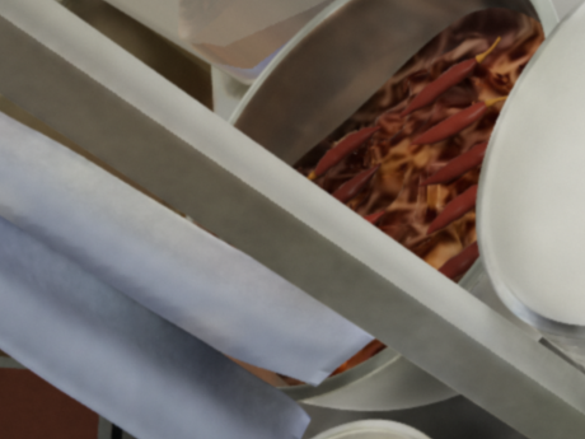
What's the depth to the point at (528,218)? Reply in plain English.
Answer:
67.1 centimetres, roughly.
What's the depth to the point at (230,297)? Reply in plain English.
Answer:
65.3 centimetres, roughly.
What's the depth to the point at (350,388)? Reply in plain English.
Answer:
75.8 centimetres, roughly.
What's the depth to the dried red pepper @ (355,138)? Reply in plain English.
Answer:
87.6 centimetres, roughly.
